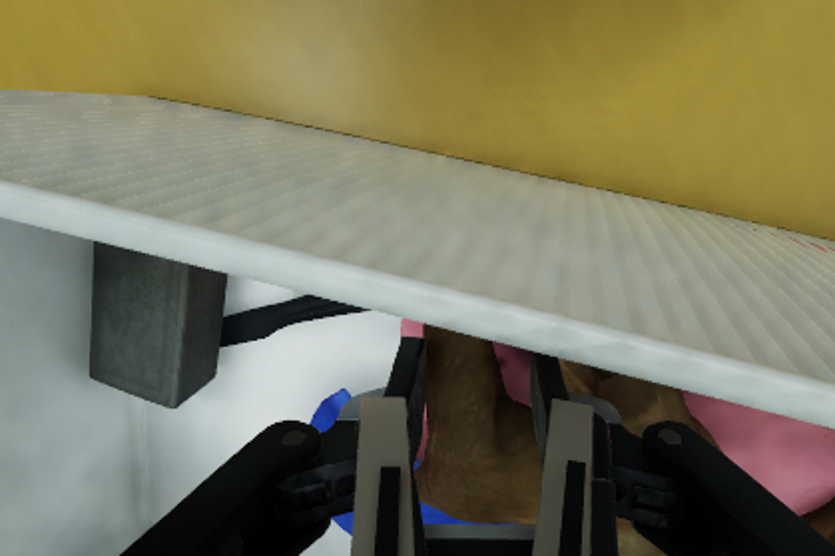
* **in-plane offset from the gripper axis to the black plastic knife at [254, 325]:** Left by 10.9 centimetres; down by 3.3 centimetres
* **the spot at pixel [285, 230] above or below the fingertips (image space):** Above
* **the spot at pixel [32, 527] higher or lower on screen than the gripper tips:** Lower
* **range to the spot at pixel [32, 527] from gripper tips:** 24.0 centimetres
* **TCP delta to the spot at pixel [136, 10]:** Left by 14.6 centimetres; up by 10.9 centimetres; forward by 10.6 centimetres
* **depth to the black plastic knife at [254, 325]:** 26.5 centimetres
